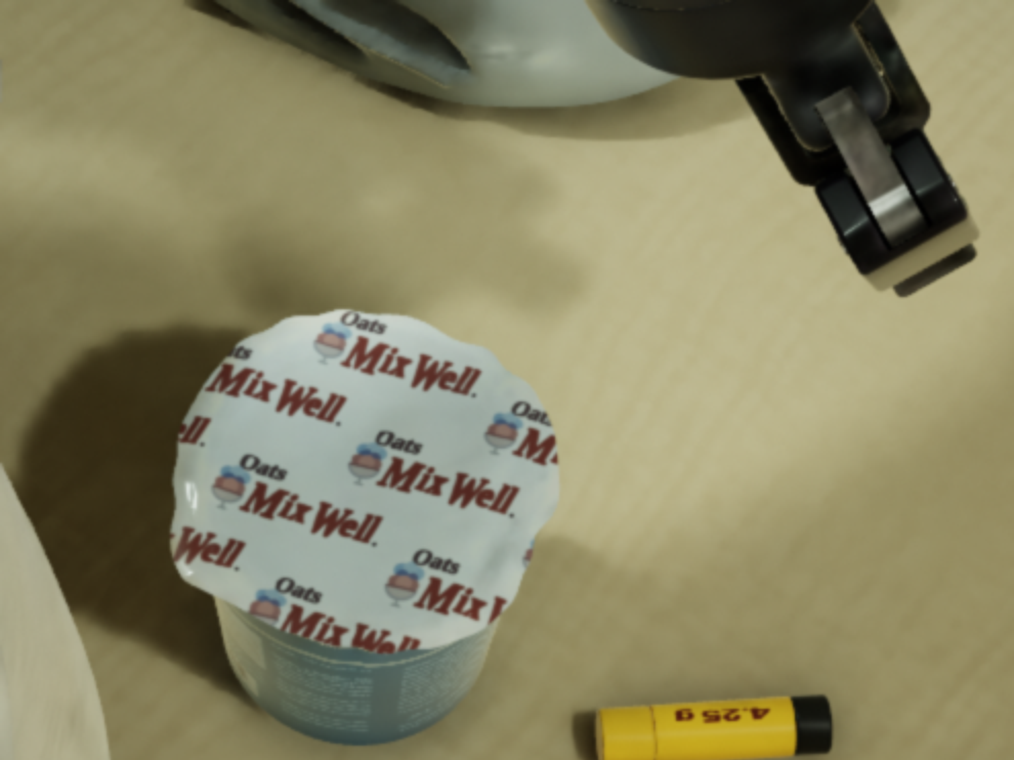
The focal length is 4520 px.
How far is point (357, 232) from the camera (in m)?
1.27
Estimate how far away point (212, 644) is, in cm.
120.4
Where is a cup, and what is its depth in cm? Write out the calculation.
Position in the image: (298, 443)
Endpoints: (259, 704), (432, 328)
Size in the image = √((432 − 259)² + (704 − 328)²) = 414 px
Physical size ≈ 11.1 cm
Depth = focal length × physical size ÷ size in the image = 4520 × 11.1 ÷ 414 = 121.2 cm
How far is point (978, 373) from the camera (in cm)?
126.7
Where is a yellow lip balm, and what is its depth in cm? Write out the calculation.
Position in the image: (705, 722)
Endpoints: (655, 735), (831, 723)
Size in the image = √((831 − 655)² + (735 − 723)²) = 176 px
Physical size ≈ 4.7 cm
Depth = focal length × physical size ÷ size in the image = 4520 × 4.7 ÷ 176 = 120.7 cm
